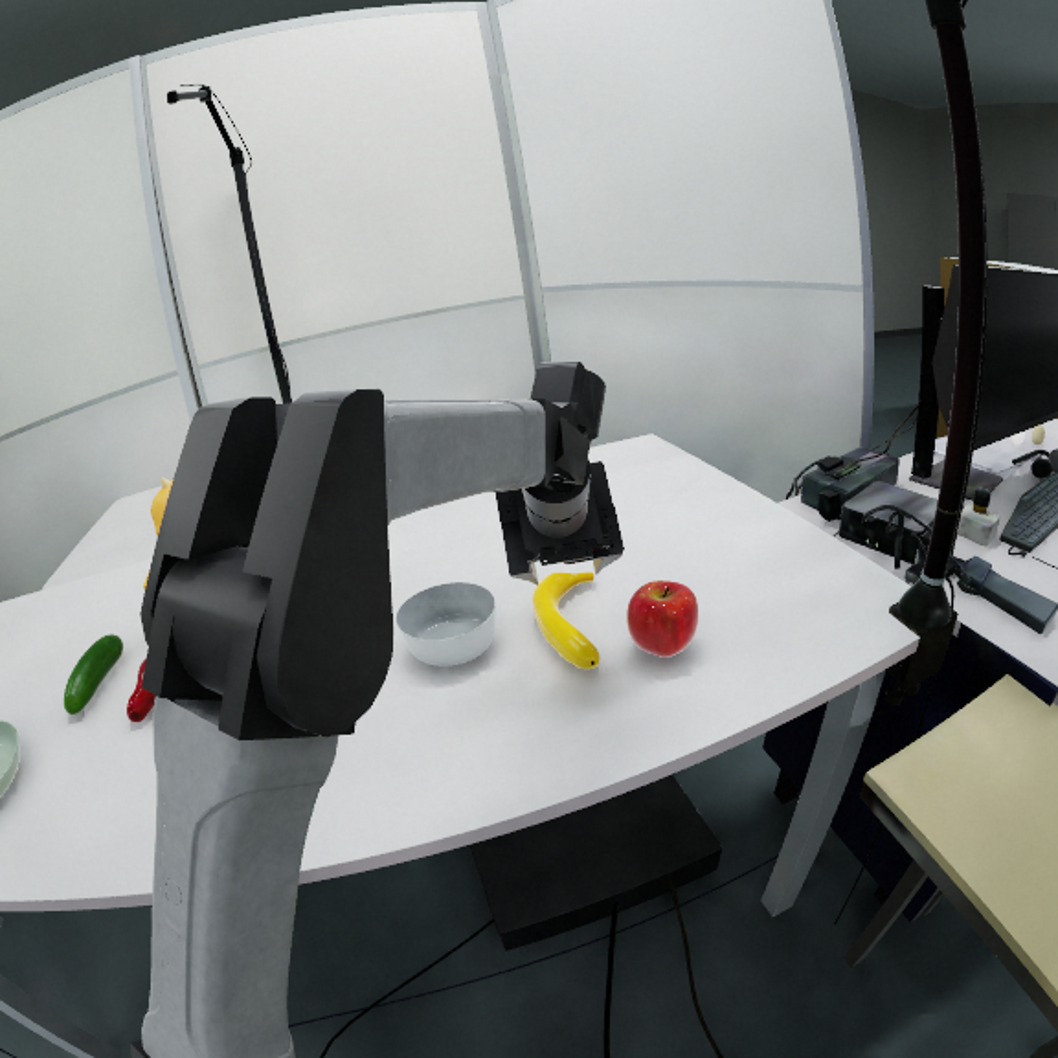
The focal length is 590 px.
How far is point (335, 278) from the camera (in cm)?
154.5
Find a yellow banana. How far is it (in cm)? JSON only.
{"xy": [546, 608], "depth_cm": 67.5}
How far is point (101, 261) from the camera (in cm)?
129.5
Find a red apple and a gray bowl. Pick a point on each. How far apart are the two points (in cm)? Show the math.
Red apple: at (651, 610), depth ≈ 58.8 cm
Gray bowl: at (439, 618), depth ≈ 74.6 cm
Gap across the image ≈ 23.0 cm
Depth gap = 74.6 − 58.8 = 15.8 cm
Total distance = √(gap across the image² + depth gap²) = √(23.0² + 15.8²) = 27.9 cm
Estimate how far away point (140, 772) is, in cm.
55.0
